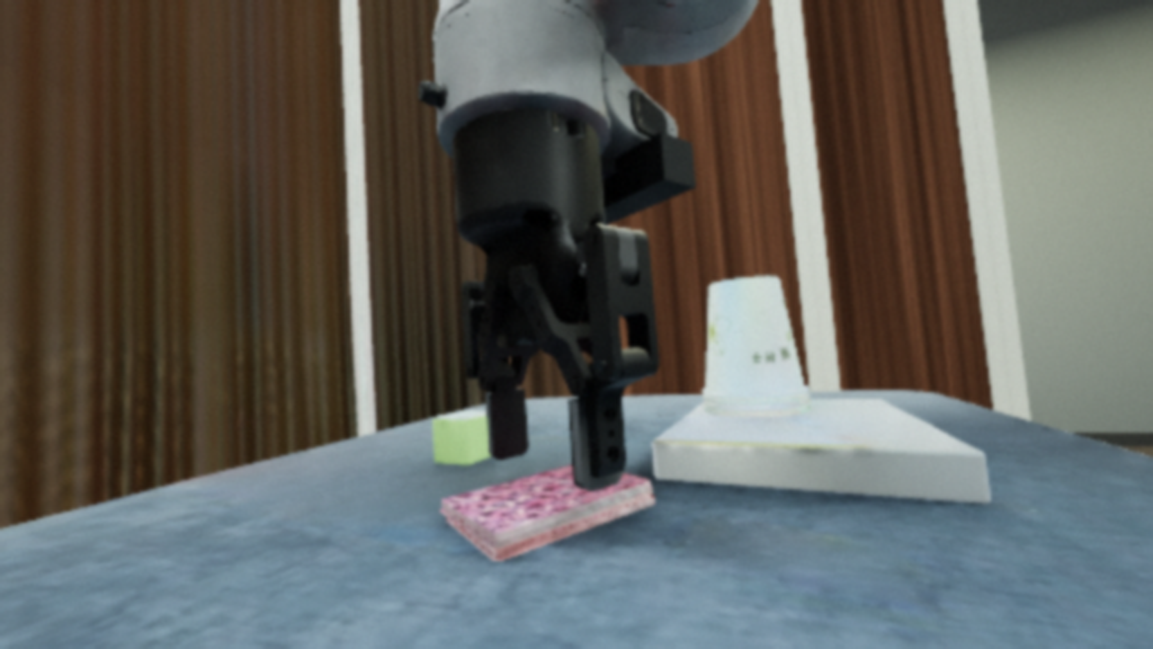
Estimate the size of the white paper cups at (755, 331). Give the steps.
Real span ≈ 9.0 cm
Edge pixels: (755, 277), (755, 398)
Span in the image = 398 - 277 = 121 px
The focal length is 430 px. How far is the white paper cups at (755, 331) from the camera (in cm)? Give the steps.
Depth = focal length × real span / span in the image = 430 × 9.0 / 121 = 32.0 cm
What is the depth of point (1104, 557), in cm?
14.2
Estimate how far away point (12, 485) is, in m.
0.42
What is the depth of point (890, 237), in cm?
105.8
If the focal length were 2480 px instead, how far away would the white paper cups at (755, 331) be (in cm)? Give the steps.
Depth = focal length × real span / span in the image = 2480 × 9.0 / 121 = 184.5 cm
